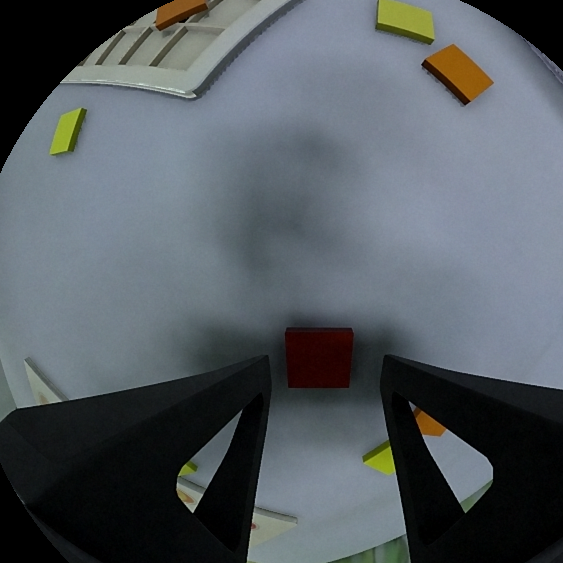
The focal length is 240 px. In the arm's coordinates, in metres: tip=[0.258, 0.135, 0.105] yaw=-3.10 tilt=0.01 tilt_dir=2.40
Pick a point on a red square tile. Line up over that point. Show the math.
Red square tile: pixel (320, 365)
Spot straight below the gripper: (325, 359)
Error right in the image ≈ -0.001 m
Error up in the image ≈ -0.002 m
Image right, in the arm's axes = (cos(yaw), sin(yaw)) = (cos(-3.10), sin(-3.10)) = (-0.999, -0.042)
Image up, in the arm's axes = (-sin(yaw), cos(yaw)) = (0.042, -0.999)
Move = error right · image right + error up · image up = -0.001 · (-0.999, -0.042) + (-0.002) · (0.042, -0.999) = (0.001, 0.002) m
New position = tip + move = (0.258, 0.135) + (0.001, 0.002) = (0.259, 0.137) m
Length of the move = √(0.001² + 0.002²) = 0.002 m
Already lined up (within 0.02 m)? 0.002 < 0.02, so yes
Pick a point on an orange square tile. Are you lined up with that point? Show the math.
Orange square tile: pixel (463, 90)
Spot straight below the gripper: (325, 359)
Error right in the image ≈ 0.056 m
Error up in the image ≈ 0.116 m
Image right, in the arm's axes = (cos(yaw), sin(yaw)) = (cos(-3.10), sin(-3.10)) = (-0.999, -0.042)
Image up, in the arm's axes = (-sin(yaw), cos(yaw)) = (0.042, -0.999)
Move = error right · image right + error up · image up = 0.056 · (-0.999, -0.042) + 0.116 · (0.042, -0.999) = (-0.051, -0.118) m
New position = tip + move = (0.258, 0.135) + (-0.051, -0.118) = (0.207, 0.017) m
Length of the move = √((-0.051)² + (-0.118)²) = 0.129 m
Lined up (within 0.02 m)? 0.129 ≥ 0.02, so no
